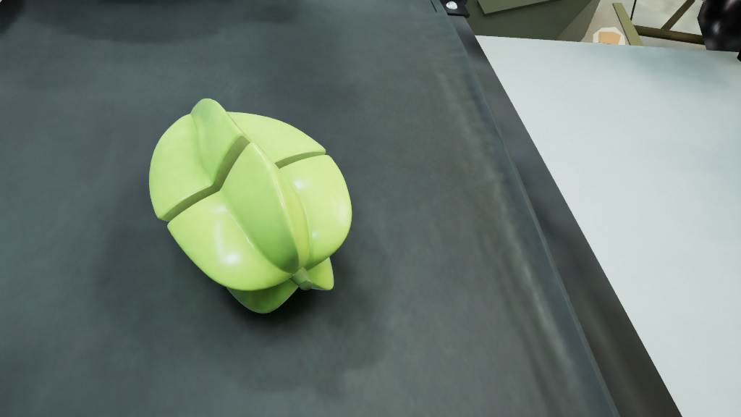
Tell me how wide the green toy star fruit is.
approx. 5 cm
